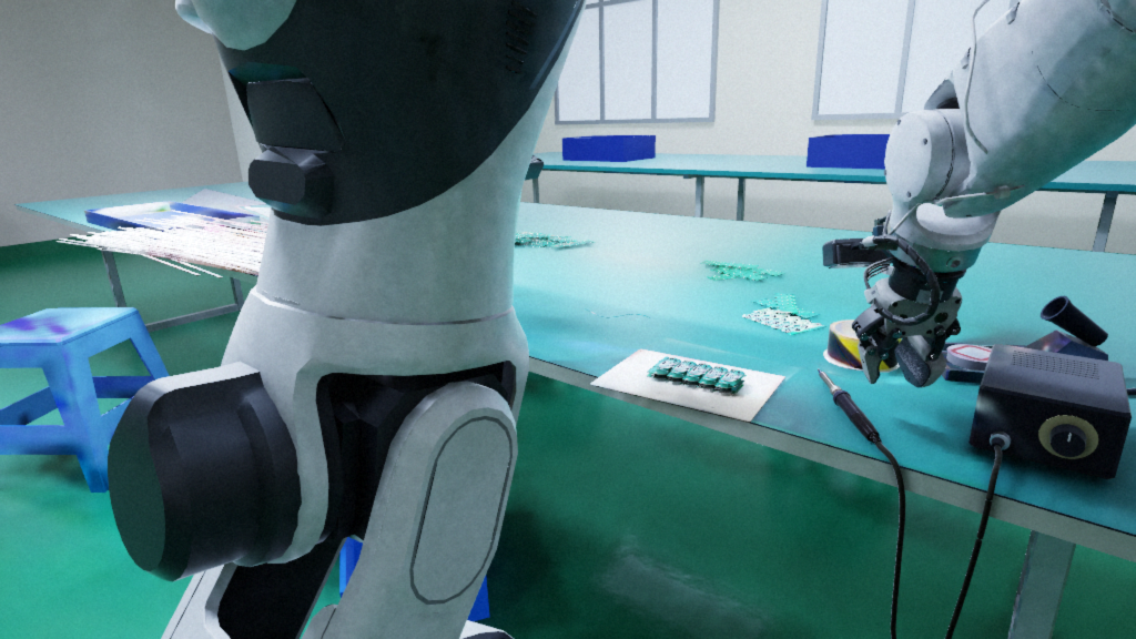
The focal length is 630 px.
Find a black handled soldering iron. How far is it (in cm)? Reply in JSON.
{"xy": [841, 395], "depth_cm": 70.0}
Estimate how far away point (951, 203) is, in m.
0.51
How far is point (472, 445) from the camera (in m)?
0.52
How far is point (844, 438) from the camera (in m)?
0.64
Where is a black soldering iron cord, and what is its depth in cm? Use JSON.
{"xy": [998, 449], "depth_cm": 57.2}
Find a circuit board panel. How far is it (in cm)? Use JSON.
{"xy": [732, 377], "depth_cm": 75.1}
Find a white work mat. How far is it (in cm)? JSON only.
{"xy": [679, 393], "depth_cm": 75.3}
